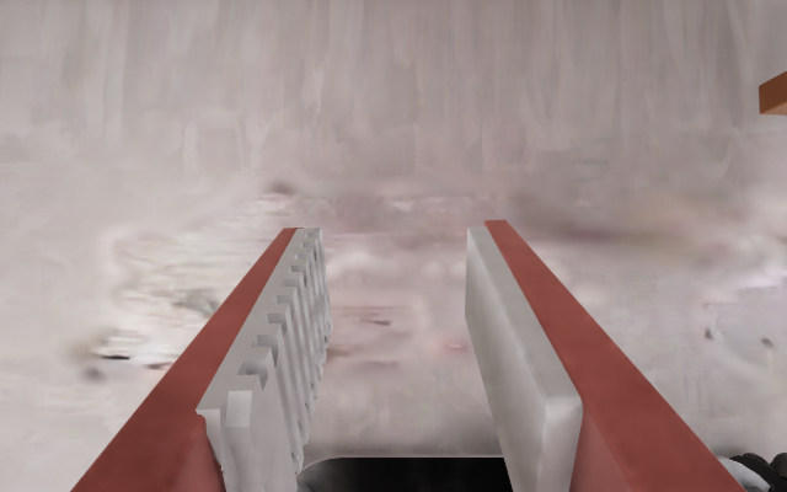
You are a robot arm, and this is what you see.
how far forward along the gripper's pointing direction is point (394, 459) relative to the finger tips
Use cm.
26.3 cm or so.
Based on the hand-eye camera, up or down to aim at point (394, 459)?
The gripper should go down.
